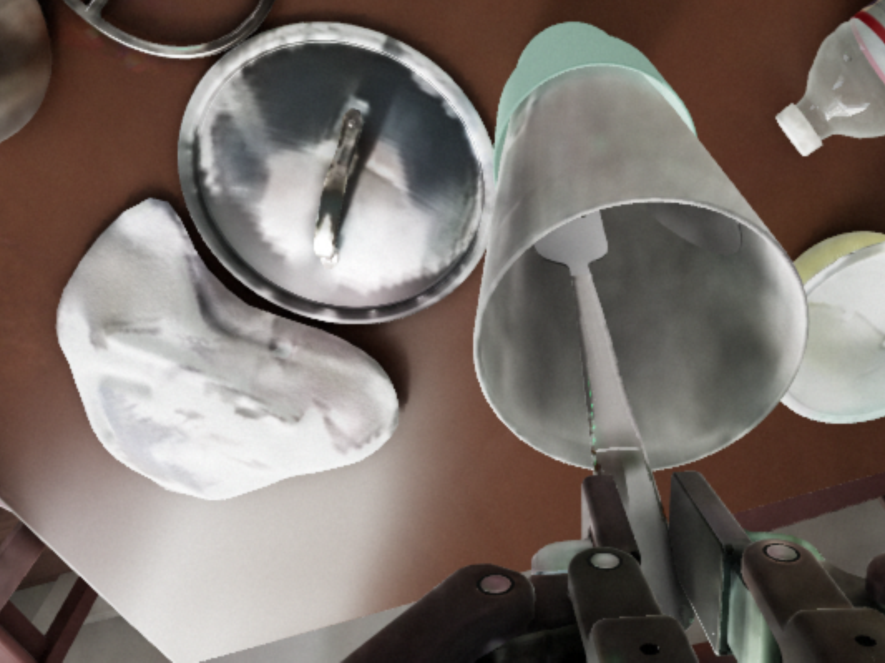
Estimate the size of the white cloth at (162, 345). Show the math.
True size: about 21.5 cm
Opposite edges: (71, 276), (326, 470)
Size in pixels = sqrt((326 - 71)^2 + (470 - 276)^2) = 320 px
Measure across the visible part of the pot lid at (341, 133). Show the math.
True size: about 19.1 cm
Opposite edges: (313, 318), (358, 26)
Size in pixels = sqrt((358 - 313)^2 + (318 - 26)^2) = 295 px
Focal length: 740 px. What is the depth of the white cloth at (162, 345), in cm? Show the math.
Distance from the camera = focal length * true size / size in pixels = 740 * 21.5 / 320 = 49.7 cm
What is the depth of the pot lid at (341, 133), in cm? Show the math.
Distance from the camera = focal length * true size / size in pixels = 740 * 19.1 / 295 = 47.9 cm
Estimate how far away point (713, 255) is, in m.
0.271
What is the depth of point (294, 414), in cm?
50.9
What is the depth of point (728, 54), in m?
0.422
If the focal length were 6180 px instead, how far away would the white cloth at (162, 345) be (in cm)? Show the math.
Distance from the camera = focal length * true size / size in pixels = 6180 * 21.5 / 320 = 415.2 cm
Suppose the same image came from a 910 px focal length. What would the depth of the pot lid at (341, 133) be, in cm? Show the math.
Distance from the camera = focal length * true size / size in pixels = 910 * 19.1 / 295 = 58.9 cm
